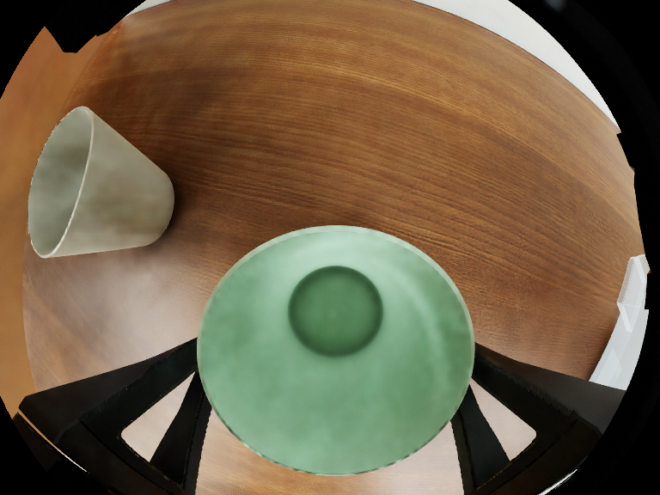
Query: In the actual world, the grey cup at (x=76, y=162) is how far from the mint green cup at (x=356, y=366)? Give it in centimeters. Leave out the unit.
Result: 21.0
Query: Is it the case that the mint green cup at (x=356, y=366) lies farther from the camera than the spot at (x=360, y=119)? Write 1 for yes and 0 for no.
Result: 0
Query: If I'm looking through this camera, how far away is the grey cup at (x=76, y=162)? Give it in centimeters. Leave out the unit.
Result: 9.1
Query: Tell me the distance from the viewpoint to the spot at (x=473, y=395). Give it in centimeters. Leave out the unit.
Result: 7.1
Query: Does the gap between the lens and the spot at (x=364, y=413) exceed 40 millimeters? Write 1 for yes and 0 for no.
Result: 1
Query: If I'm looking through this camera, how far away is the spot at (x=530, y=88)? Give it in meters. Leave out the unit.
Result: 0.147
